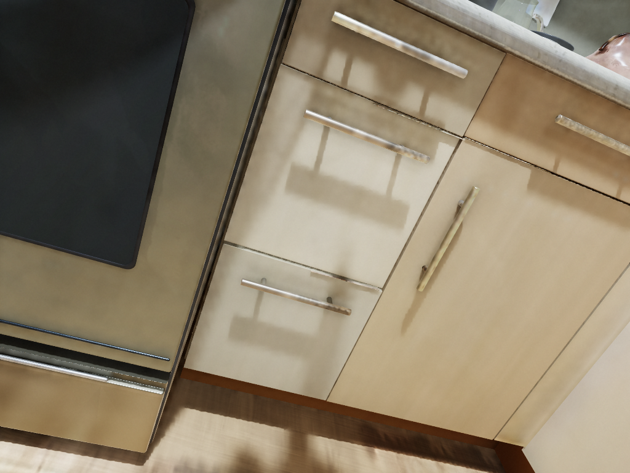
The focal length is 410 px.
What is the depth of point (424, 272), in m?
0.727
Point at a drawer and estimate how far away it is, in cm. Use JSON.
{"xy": [363, 193], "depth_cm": 66.0}
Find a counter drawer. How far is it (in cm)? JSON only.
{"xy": [576, 148], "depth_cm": 65.0}
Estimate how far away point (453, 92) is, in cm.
59.9
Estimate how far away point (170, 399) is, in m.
0.866
